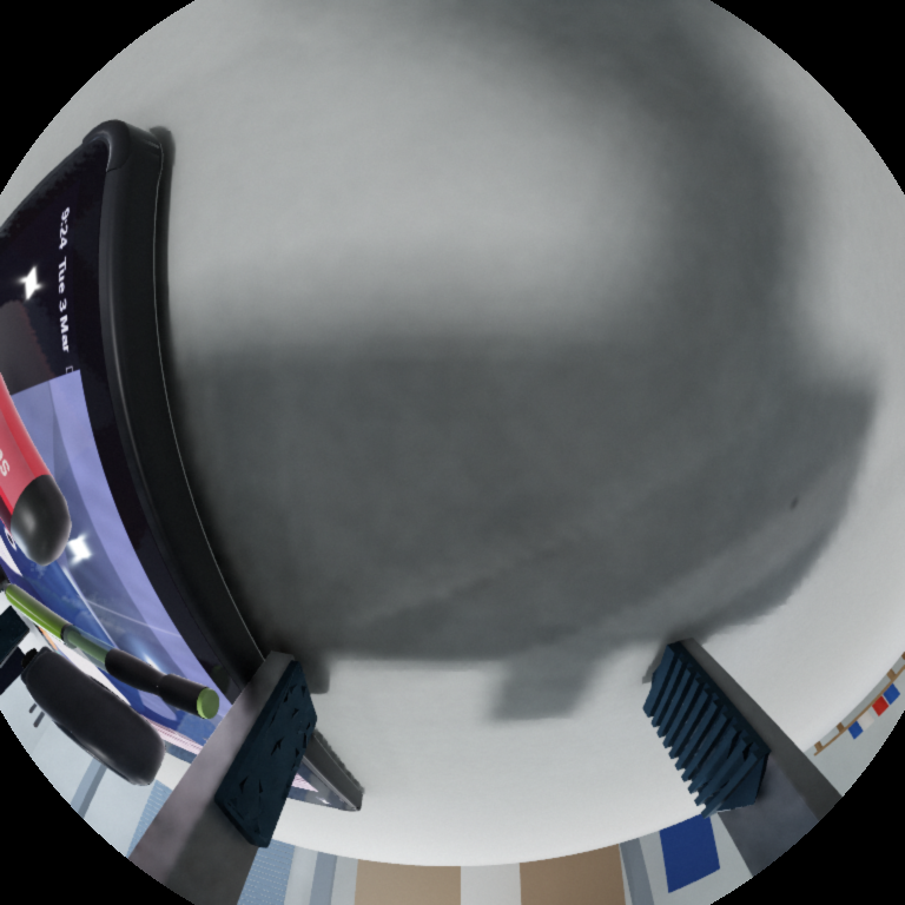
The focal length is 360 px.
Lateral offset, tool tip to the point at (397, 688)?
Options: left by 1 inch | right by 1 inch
left by 1 inch
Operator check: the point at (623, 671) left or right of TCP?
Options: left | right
right
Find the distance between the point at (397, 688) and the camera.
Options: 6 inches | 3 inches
3 inches
